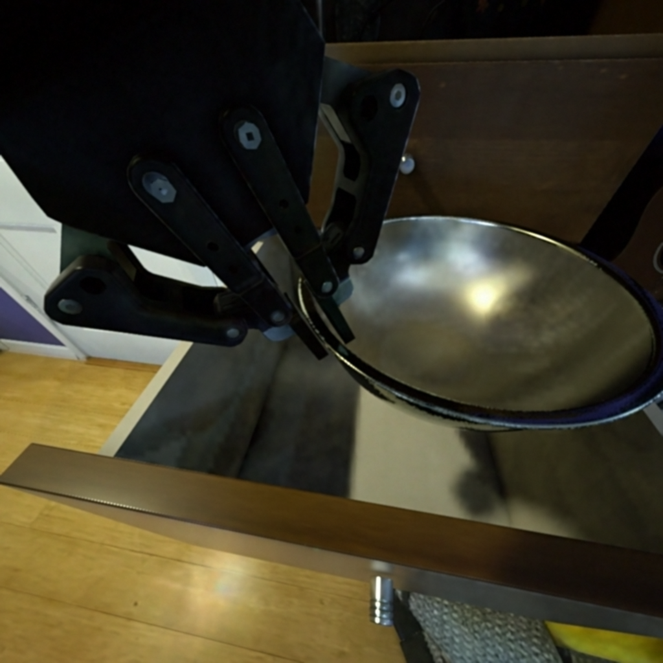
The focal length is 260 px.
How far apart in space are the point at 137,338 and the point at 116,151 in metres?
1.438

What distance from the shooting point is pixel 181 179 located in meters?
0.066

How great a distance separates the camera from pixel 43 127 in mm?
55

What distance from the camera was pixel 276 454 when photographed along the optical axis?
31.9cm

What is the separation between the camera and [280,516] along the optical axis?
0.105 metres

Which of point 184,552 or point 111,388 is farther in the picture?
point 111,388

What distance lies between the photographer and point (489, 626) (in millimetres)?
577

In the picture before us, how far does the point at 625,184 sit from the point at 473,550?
681 mm

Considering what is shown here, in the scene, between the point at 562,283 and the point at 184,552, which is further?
the point at 184,552

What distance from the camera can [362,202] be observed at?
9.4 cm

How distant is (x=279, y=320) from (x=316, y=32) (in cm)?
8.5

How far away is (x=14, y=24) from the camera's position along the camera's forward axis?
3.6 centimetres

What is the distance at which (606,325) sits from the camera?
0.157 meters

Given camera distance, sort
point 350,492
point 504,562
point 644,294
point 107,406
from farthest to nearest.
point 107,406 → point 350,492 → point 644,294 → point 504,562

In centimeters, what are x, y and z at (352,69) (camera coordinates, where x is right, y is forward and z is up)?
(0.6, 7.5, 7.5)

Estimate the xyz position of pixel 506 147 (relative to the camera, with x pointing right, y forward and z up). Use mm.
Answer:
(140, 210, 147)

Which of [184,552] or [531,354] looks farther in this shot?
[184,552]

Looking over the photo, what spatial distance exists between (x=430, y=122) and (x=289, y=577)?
1.107 metres

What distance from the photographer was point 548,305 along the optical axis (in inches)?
7.76

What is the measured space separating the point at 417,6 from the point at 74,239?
2.058 feet

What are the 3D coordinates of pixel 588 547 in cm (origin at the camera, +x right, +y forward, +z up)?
(9.5, 9.7, -8.0)

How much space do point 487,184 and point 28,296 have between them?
5.530 feet

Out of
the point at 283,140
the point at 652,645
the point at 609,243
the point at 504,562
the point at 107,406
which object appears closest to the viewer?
the point at 283,140
